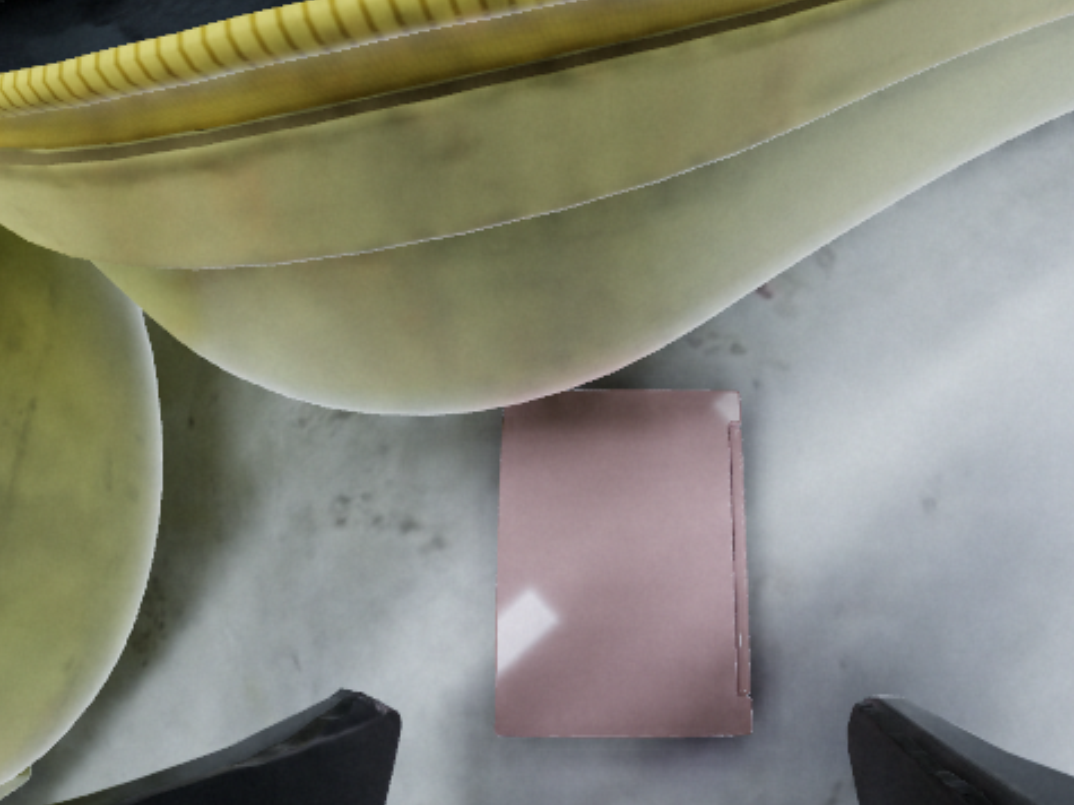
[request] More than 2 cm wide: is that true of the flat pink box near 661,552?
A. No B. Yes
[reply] B.
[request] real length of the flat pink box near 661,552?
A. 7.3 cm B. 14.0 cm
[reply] A.
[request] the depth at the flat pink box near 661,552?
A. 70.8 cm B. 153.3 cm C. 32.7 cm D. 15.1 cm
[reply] D.
